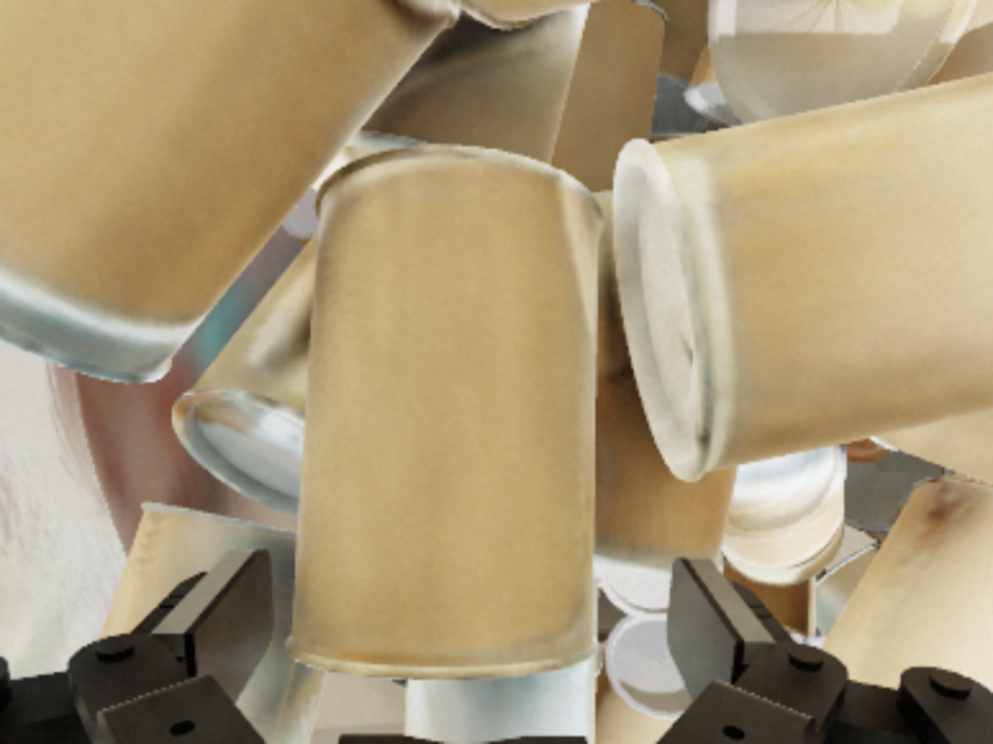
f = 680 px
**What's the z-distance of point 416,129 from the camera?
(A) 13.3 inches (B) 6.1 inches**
(B)

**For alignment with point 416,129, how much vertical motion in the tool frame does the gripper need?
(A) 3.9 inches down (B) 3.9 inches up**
(B)

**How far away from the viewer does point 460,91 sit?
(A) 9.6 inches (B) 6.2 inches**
(B)

